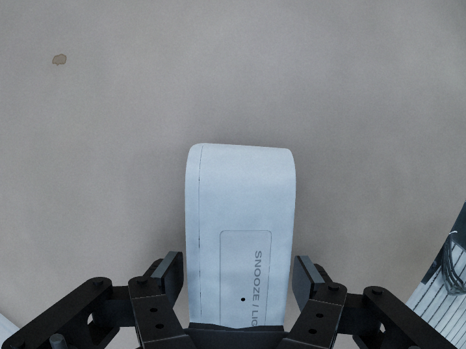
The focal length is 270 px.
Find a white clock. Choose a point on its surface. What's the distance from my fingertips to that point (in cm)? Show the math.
Where the fingertips would meet: pixel (238, 270), depth ≈ 14.6 cm
White clock: pixel (223, 212), depth ≈ 10.9 cm
Forward = object depth - fingertip depth = 10.9 - 14.6 = -3.7 cm
Right of the fingertips ≈ -0.6 cm
Down from the fingertips ≈ -3.6 cm
Total distance = √(forward² + right² + down²) = √((-3.7)² + (-0.6)² + (-3.6)²) = 5.2 cm
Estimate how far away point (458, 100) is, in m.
0.17
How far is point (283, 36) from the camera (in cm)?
16.4
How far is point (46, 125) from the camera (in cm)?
17.4
